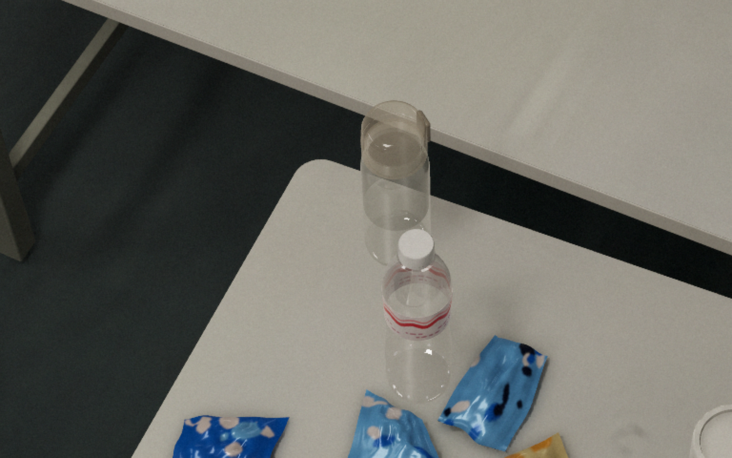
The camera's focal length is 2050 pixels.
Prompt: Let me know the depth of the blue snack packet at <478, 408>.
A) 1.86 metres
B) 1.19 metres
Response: A) 1.86 metres

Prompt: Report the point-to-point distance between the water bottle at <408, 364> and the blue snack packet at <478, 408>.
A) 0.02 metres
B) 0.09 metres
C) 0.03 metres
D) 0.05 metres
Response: B) 0.09 metres

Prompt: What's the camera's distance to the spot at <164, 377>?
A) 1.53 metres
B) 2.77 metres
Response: B) 2.77 metres

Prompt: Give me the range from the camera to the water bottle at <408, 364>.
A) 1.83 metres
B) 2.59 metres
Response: A) 1.83 metres

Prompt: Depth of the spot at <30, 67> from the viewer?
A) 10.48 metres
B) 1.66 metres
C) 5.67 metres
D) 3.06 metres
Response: D) 3.06 metres

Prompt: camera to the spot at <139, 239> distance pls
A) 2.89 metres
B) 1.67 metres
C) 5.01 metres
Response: A) 2.89 metres

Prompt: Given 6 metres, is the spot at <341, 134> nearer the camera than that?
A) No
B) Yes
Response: B) Yes

